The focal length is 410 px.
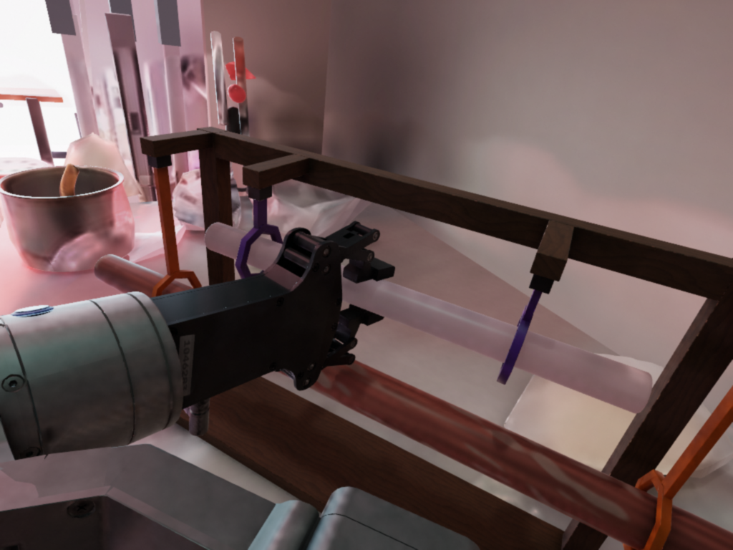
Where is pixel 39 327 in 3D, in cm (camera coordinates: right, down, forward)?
(-10.4, 1.7, 13.1)

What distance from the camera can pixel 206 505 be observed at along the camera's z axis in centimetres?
10.4

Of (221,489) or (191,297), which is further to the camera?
(191,297)

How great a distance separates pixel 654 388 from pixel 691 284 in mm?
80

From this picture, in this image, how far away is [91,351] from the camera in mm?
133

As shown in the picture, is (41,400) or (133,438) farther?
(133,438)

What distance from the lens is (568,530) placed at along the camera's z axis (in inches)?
13.38

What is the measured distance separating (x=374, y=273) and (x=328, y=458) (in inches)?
8.64

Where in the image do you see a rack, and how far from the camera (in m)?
(603, 243), 0.235 m

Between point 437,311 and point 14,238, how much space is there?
2.197 feet

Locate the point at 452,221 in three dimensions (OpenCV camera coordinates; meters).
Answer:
(0.057, -0.035, 0.272)

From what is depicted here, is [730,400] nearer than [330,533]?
No

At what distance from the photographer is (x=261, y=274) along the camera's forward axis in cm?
21.2

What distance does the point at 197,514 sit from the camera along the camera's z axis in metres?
0.10

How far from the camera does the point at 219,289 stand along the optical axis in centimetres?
19.0

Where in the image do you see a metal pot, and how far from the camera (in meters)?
(59, 216), 0.590 meters

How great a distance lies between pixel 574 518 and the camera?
0.24 meters

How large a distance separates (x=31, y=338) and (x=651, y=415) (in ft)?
1.05

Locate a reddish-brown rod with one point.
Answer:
(610,505)

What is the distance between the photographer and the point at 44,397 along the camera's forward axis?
12.1 cm
